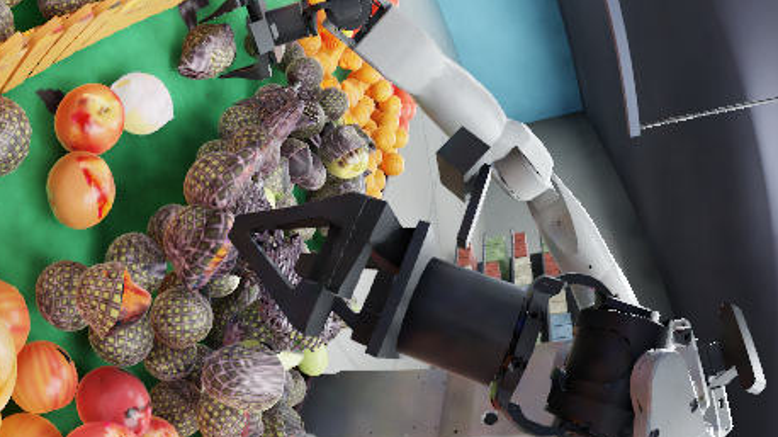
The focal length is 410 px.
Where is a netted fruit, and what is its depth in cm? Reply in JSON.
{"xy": [197, 252], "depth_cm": 38.6}
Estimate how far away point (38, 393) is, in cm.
27.1
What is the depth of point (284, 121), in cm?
54.1
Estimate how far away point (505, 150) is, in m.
0.650
